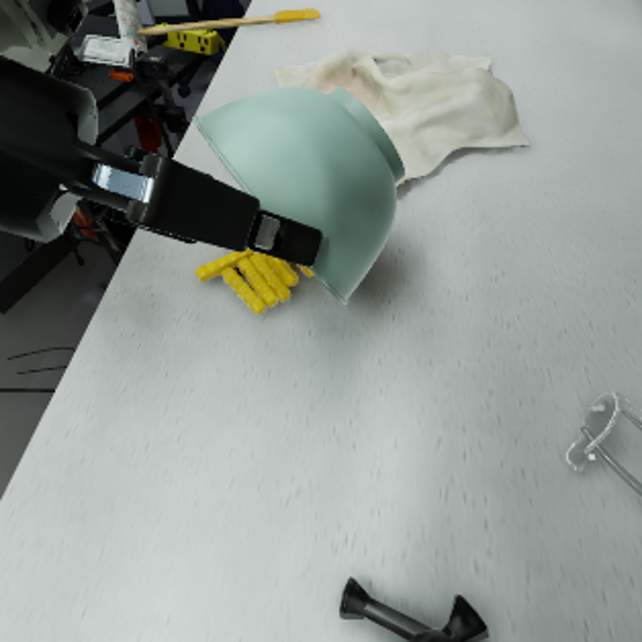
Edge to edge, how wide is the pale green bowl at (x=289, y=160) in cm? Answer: 12.2
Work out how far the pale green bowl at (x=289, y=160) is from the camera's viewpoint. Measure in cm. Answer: 24.2
